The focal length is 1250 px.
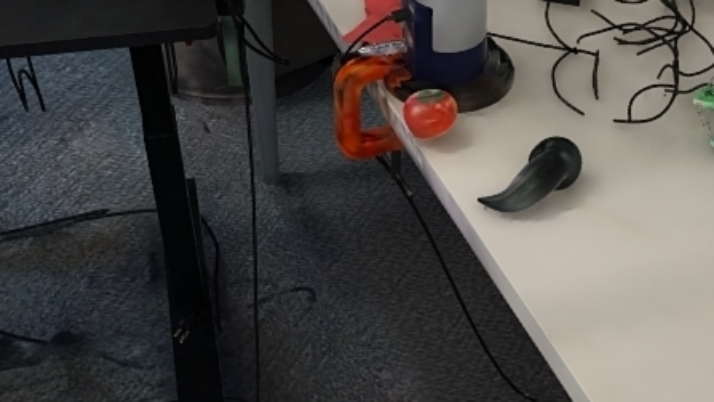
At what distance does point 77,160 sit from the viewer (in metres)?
2.57

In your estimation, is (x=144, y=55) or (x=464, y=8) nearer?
(x=464, y=8)

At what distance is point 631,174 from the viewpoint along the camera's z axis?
1.38 meters

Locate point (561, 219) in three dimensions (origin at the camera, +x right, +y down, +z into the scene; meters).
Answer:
(0.218, 0.019, 1.324)

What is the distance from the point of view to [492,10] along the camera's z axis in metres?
1.63

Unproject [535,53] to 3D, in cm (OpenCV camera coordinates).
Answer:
(22.2, -18.3, 155.4)

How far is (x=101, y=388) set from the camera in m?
2.12

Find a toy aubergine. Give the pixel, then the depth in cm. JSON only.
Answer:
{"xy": [535, 181], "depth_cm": 131.7}

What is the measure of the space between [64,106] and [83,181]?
253 millimetres

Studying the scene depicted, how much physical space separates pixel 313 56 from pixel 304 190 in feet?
1.10

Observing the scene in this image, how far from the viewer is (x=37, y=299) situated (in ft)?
7.49

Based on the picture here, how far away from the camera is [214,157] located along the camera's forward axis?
2575 mm

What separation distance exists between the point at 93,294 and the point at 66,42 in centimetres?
88.1

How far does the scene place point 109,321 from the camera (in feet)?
7.34

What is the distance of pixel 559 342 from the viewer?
3.906 ft

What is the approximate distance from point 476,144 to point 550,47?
0.22 m
